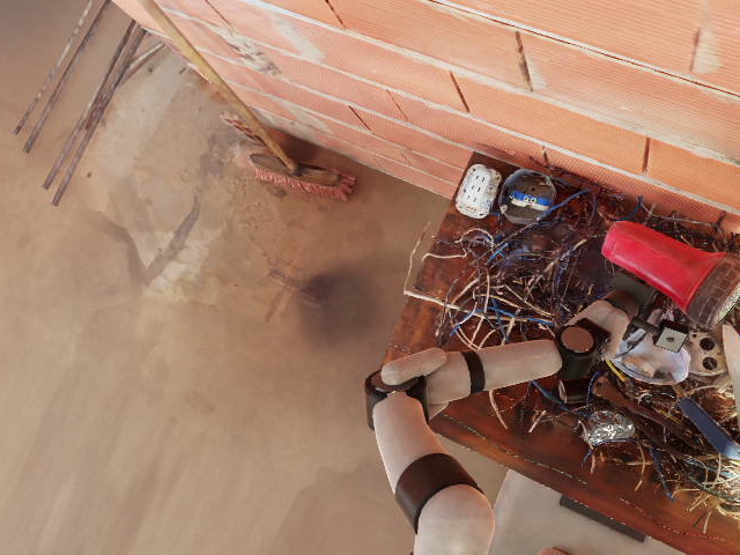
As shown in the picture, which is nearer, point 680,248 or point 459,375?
point 459,375

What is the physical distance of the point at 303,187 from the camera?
8.029 ft

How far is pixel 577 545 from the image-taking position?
191.3 centimetres

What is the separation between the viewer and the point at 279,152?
88.13 inches

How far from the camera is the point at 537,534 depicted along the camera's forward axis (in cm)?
194.2

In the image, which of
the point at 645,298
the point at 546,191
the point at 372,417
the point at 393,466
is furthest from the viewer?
the point at 546,191

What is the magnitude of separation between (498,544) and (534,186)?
921 millimetres

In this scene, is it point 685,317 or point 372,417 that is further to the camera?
point 685,317

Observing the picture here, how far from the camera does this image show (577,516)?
6.310 ft

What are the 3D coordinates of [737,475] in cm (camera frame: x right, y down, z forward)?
(58.0, 31.3, 131.1)

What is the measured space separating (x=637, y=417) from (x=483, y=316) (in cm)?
30.8

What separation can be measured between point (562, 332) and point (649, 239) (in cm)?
23.3

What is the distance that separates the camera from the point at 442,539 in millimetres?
866

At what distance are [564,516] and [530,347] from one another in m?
0.893

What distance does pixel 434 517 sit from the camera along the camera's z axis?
87.4 centimetres

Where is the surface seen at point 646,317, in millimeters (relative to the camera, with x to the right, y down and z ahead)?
(470, 68, 1407)

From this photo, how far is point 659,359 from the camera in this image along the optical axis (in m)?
1.385
